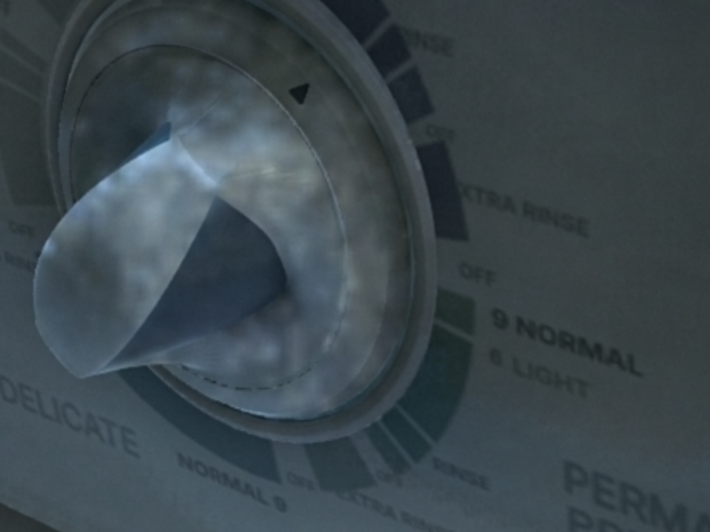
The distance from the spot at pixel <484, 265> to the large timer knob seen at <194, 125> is 4 cm.
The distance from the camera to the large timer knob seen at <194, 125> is 29 cm.
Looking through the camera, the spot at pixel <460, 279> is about 29 cm away.
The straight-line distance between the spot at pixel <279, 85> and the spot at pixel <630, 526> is 7 cm.
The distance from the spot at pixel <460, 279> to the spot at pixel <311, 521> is 6 cm.
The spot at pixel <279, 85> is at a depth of 29 cm.
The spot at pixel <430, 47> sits 28 cm from the camera.
